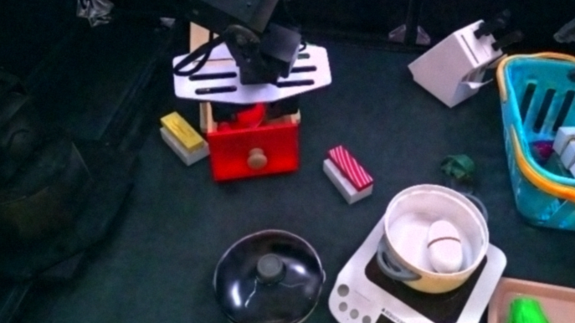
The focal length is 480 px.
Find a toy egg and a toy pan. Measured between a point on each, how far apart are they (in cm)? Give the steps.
Toy egg: pixel (452, 252), depth ≈ 52.5 cm
Toy pan: pixel (258, 288), depth ≈ 50.2 cm
Gap in the image plane ≈ 21.1 cm
Depth gap = 52.5 - 50.2 = 2.3 cm
Distance = √(gap in the image plane² + depth gap²) = √(21.1² + 2.3²) = 21.2 cm
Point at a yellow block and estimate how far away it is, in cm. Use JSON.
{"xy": [181, 131], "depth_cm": 67.0}
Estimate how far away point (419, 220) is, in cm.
59.3
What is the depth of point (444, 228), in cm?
54.4
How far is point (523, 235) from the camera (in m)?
0.637
